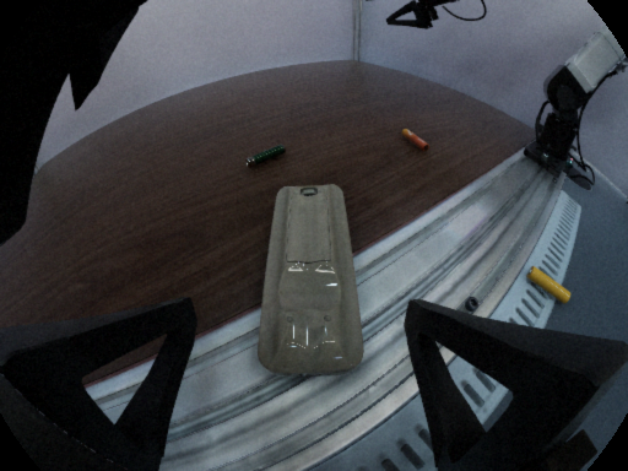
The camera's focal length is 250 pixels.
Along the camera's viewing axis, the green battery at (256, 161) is 23.1 centimetres out.
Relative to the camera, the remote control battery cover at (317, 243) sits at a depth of 13.5 centimetres.
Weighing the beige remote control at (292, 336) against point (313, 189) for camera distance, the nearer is the beige remote control at (292, 336).
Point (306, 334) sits 10.2 centimetres from the camera.
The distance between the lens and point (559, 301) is 11.6 centimetres.
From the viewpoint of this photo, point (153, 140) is 31.8 centimetres away.
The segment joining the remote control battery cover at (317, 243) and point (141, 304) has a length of 12.5 centimetres.
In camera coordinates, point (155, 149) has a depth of 29.3 centimetres.
